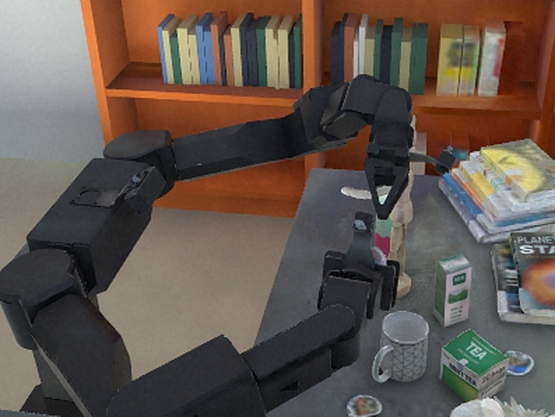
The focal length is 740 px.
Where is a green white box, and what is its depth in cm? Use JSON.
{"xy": [459, 361], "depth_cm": 120.8}
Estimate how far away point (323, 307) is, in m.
0.960
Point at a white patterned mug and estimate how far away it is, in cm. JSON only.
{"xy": [408, 346], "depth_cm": 122.7}
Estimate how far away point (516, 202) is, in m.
1.565
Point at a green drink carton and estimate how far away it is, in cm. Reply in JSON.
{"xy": [449, 311], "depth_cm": 136.3}
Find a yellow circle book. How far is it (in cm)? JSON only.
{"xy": [531, 182], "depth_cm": 158.7}
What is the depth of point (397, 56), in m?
2.639
